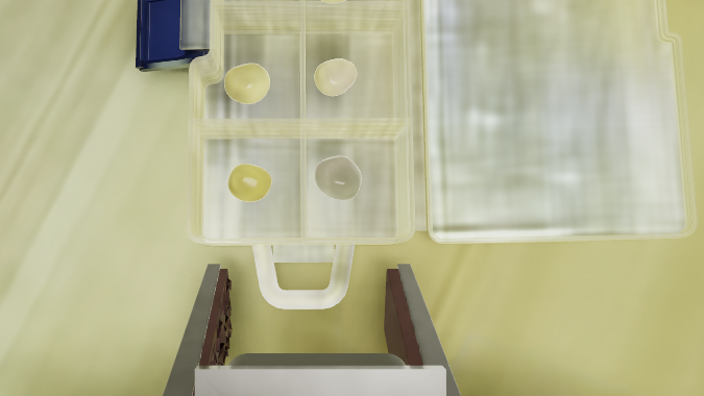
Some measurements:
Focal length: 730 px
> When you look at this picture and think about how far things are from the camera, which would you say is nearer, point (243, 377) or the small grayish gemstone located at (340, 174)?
point (243, 377)
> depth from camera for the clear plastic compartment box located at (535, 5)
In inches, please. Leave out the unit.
8
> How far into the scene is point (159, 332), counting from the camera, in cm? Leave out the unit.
22
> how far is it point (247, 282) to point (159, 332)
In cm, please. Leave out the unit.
3
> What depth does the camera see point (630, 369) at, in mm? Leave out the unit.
232
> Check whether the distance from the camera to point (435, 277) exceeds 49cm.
no
